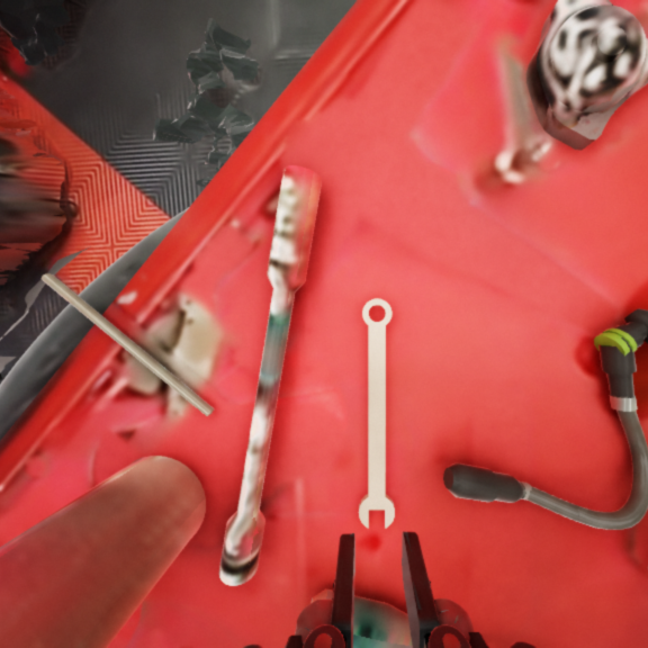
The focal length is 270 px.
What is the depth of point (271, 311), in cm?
16.2
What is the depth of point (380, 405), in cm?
17.7
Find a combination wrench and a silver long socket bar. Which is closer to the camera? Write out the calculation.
Combination wrench: pixel (379, 390), depth ≈ 17.7 cm
Silver long socket bar: pixel (304, 208), depth ≈ 15.6 cm
Comparison: 15.6 < 17.7
Closer to the camera: silver long socket bar
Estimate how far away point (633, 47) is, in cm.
15.2
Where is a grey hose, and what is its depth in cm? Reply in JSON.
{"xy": [630, 518], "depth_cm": 16.2}
